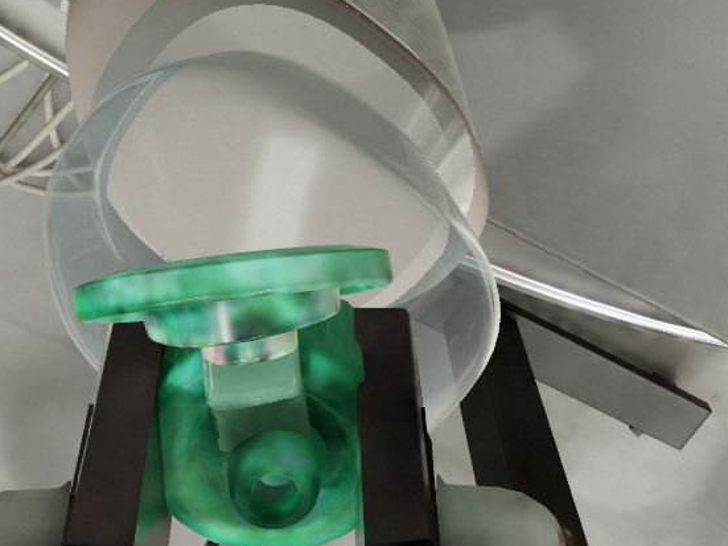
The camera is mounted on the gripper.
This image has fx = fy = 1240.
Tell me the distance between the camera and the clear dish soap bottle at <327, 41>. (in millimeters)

189

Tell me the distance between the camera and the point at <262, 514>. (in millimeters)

132

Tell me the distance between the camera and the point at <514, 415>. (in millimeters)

1139

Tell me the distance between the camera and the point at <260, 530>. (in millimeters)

140

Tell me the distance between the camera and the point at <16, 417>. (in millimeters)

1455

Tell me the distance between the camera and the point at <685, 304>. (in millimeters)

437

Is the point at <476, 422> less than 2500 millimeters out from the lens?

yes

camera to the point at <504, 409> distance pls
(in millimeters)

1139

